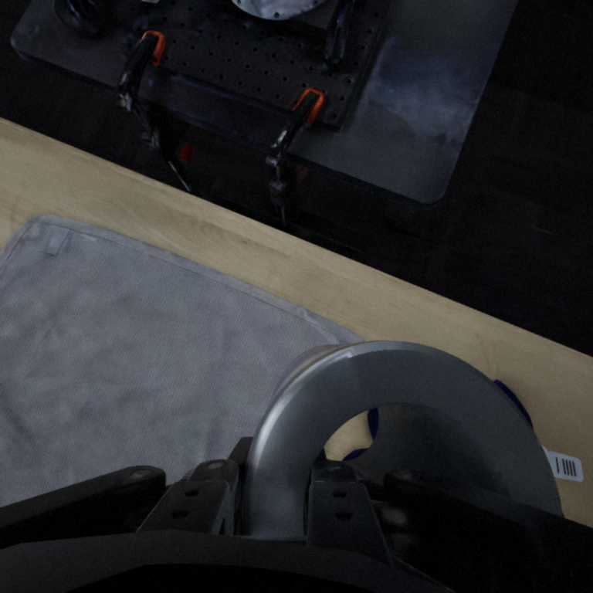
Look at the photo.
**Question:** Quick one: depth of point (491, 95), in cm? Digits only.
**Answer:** 137.8

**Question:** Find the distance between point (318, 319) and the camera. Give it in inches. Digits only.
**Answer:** 15.4

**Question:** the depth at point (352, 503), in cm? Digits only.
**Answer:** 6.5

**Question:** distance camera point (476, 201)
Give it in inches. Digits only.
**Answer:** 51.8

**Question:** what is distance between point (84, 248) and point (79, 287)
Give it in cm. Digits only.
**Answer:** 4.5

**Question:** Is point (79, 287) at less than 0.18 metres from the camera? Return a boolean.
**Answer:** False

